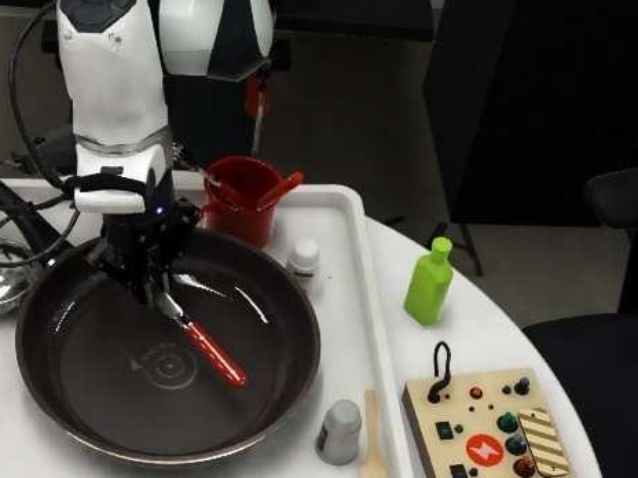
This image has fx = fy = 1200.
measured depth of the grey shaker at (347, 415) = 4 ft
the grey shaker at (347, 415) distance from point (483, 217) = 5 ft
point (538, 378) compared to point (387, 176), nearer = point (538, 378)
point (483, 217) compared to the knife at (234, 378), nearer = the knife at (234, 378)
